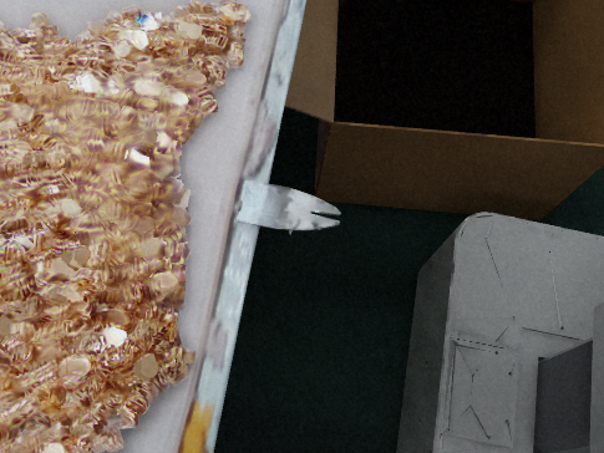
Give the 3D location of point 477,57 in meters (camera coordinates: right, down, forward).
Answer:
(0.334, -0.321, 1.402)

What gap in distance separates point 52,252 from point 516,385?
2.274 ft

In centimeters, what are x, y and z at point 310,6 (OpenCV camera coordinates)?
(1.2, -31.1, 103.9)

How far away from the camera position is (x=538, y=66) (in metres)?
1.400

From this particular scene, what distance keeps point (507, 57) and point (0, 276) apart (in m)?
1.218

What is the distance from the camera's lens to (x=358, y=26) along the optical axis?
4.570ft

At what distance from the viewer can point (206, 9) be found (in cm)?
47.6

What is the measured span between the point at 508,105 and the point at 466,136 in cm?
38.3

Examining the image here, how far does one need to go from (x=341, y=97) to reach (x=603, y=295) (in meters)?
0.581

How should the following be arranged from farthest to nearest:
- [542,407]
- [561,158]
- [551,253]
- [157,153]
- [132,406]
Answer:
[561,158] > [551,253] > [542,407] > [157,153] > [132,406]

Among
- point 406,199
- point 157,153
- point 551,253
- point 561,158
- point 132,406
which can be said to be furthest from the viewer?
point 406,199

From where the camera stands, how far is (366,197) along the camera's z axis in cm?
124.1

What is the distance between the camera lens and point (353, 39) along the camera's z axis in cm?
138.1

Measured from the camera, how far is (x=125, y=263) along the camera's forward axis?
39.9 cm

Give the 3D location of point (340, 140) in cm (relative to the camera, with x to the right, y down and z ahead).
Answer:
(5.6, -12.5, 105.8)

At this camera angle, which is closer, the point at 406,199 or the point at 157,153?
the point at 157,153

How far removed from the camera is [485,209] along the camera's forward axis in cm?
127.0

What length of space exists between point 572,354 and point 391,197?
46.3 centimetres

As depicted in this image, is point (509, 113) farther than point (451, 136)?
Yes

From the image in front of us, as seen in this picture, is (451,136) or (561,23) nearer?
(451,136)

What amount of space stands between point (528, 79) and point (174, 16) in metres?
1.073

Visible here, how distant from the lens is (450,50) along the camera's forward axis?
4.593 feet

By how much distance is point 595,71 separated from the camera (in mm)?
1158
